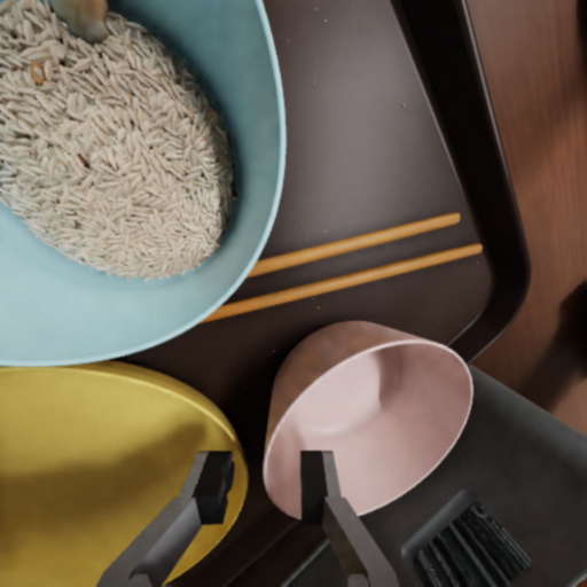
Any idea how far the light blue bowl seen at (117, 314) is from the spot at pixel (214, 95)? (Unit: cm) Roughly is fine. 9 cm
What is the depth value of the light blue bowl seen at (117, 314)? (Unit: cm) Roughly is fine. 7 cm
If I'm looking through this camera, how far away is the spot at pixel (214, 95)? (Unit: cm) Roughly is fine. 7 cm
